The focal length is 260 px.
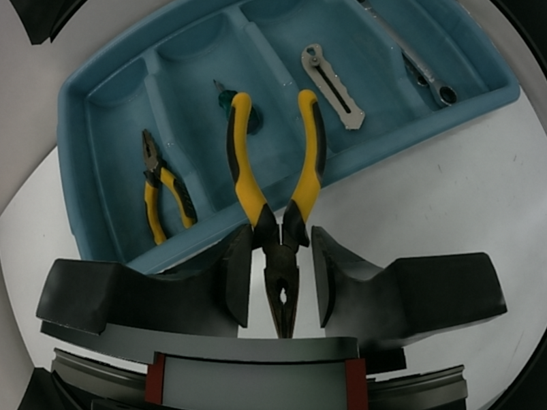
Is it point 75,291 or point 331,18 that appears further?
point 331,18

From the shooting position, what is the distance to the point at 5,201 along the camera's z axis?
1.176 feet

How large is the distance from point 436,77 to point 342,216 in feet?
0.734

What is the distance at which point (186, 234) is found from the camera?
196 mm

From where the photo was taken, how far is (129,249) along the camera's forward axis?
0.861ft

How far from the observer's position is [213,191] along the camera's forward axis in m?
0.262

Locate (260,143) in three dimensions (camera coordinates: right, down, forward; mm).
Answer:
(-15, -72, 294)

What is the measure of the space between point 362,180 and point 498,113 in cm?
26.2

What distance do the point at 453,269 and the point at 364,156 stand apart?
0.164 m

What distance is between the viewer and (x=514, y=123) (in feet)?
0.852

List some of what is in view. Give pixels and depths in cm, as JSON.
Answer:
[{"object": "yellow black pliers", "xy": [149, 154], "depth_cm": 30.2}, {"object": "silver utility knife", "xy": [347, 115], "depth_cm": 27.9}]

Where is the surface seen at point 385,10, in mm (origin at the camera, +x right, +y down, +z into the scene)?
(163, -304, 292)

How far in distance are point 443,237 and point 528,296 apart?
196 mm

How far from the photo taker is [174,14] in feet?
0.806

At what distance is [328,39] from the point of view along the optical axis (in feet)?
0.957

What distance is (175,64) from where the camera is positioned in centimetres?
31.1

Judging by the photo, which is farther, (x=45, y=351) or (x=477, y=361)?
(x=45, y=351)

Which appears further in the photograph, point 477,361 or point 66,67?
point 66,67
